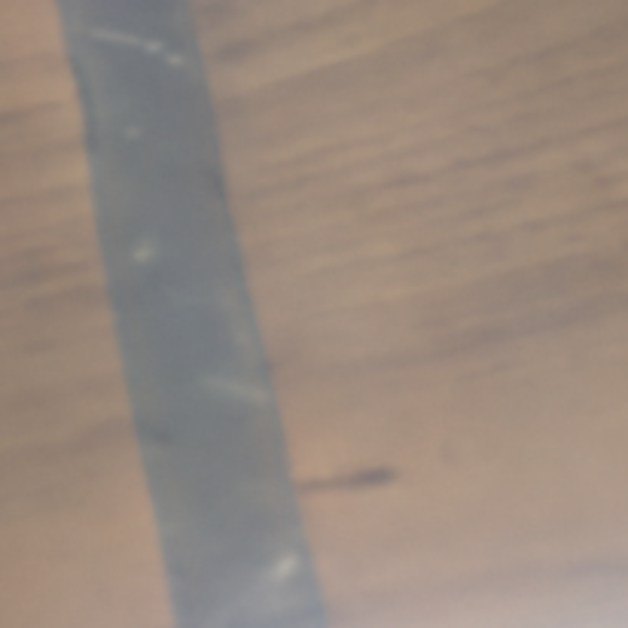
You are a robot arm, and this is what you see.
**From where the camera stands, is the point at 175,53 or the point at 559,440 closer?
(A) the point at 175,53
(B) the point at 559,440**
B

**Estimate depth: the point at 233,217.
(A) 73 mm
(B) 152 mm
(C) 316 mm
(D) 35 mm**
B

**what's the real distance the point at 559,440 to the point at 4,556
(A) 129 mm
(B) 26 mm
(C) 75 mm
(D) 44 mm**
C

